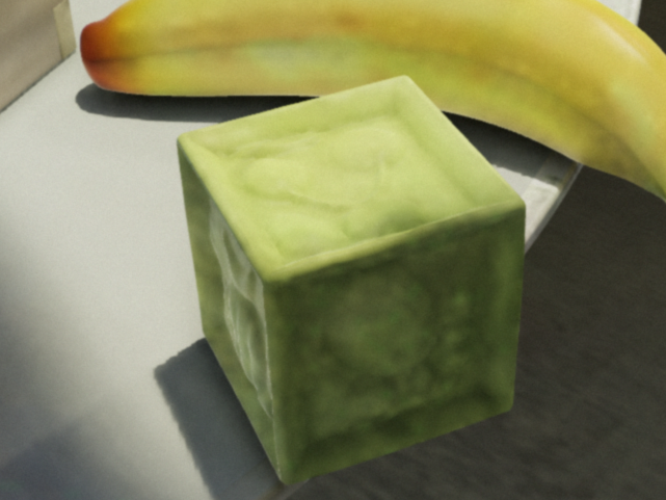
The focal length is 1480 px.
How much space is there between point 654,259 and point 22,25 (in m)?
1.71

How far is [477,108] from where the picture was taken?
1.285ft

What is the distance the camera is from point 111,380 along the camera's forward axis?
0.33 meters

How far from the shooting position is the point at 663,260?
2045 millimetres

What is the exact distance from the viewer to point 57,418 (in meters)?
0.32

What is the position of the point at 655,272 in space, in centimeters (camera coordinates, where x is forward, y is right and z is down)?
(202.5, 43.9, 3.1)

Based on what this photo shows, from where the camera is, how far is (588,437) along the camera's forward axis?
1787 mm

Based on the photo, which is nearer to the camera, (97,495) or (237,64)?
(97,495)

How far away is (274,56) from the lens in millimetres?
400

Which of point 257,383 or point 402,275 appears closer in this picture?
point 402,275

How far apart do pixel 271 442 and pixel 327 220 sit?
50 millimetres

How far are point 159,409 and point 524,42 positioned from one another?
13.3cm

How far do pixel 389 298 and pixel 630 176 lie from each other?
11.2cm

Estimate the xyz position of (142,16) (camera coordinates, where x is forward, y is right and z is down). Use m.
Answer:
(0.405, -0.052, -0.064)

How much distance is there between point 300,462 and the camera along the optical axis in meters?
0.30

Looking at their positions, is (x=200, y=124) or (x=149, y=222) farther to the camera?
(x=200, y=124)

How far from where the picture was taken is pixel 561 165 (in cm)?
38.8
